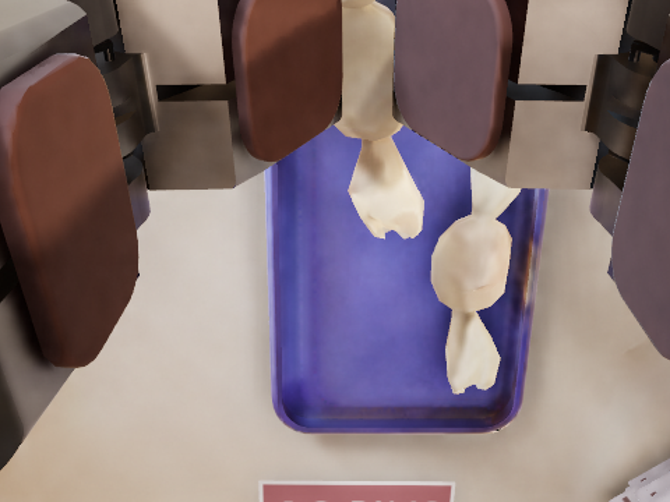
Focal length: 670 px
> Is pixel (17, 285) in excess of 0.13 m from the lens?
no
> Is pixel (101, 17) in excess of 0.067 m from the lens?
yes
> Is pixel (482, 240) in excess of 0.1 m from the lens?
yes
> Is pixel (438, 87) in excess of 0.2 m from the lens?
no
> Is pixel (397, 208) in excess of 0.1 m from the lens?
yes
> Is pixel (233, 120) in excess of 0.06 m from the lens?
yes
